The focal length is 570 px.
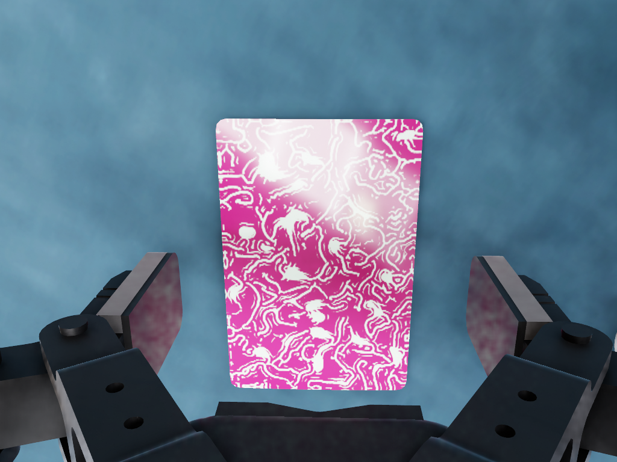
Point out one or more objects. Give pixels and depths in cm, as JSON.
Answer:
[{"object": "pink patterned rectangle", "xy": [287, 271], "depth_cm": 17.0}]

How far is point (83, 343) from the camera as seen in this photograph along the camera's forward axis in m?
0.101

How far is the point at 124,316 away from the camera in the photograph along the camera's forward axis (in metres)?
0.113

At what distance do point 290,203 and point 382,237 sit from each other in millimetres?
28

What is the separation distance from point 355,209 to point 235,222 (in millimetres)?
35

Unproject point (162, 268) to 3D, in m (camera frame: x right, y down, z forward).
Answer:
(-0.034, 0.009, 0.136)

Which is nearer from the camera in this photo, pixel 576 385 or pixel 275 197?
pixel 576 385

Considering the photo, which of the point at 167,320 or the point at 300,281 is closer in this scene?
the point at 167,320

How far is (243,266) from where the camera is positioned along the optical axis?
0.170m

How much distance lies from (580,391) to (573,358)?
0.018m

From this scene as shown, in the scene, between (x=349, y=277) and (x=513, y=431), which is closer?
(x=513, y=431)

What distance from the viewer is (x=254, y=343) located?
179mm

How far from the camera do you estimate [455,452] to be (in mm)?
65

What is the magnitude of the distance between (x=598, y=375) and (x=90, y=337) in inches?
3.40

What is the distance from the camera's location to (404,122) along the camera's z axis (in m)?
0.154

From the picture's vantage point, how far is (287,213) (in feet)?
0.536

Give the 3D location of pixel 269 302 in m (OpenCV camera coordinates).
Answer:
(-0.012, 0.022, 0.174)

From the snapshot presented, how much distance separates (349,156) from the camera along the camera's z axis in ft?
0.516
